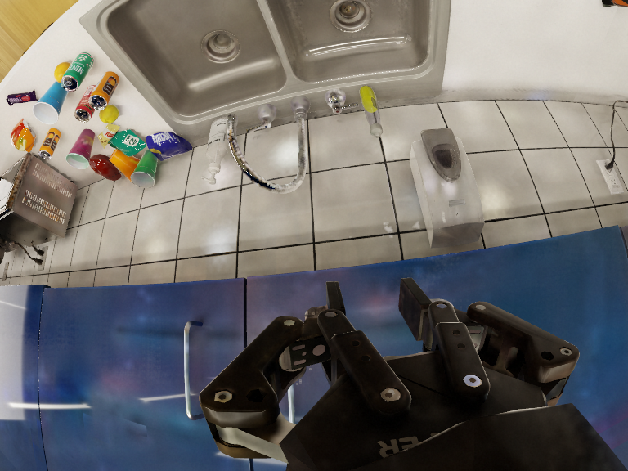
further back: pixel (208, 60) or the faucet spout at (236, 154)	pixel (208, 60)
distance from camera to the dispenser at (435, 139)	61 cm
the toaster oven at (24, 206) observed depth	72 cm
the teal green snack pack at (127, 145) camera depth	79 cm
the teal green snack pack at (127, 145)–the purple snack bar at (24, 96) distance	42 cm
